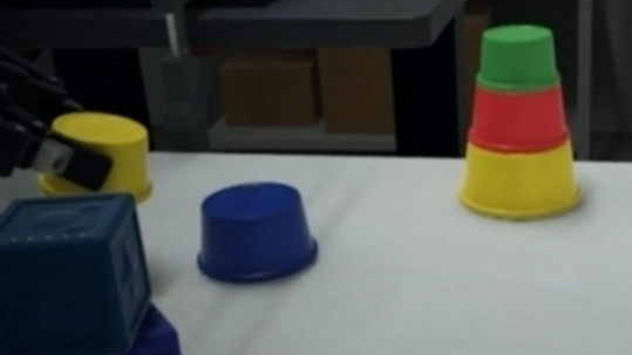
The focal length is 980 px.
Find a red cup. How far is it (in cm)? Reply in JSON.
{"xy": [516, 127], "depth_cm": 65.3}
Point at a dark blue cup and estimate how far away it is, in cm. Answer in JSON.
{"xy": [251, 216], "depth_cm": 58.6}
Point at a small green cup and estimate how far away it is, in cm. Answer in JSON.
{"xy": [528, 67], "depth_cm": 64.4}
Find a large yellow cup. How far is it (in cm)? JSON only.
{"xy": [494, 181], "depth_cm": 66.3}
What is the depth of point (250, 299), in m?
0.575
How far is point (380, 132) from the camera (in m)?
2.537
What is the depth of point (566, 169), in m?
0.672
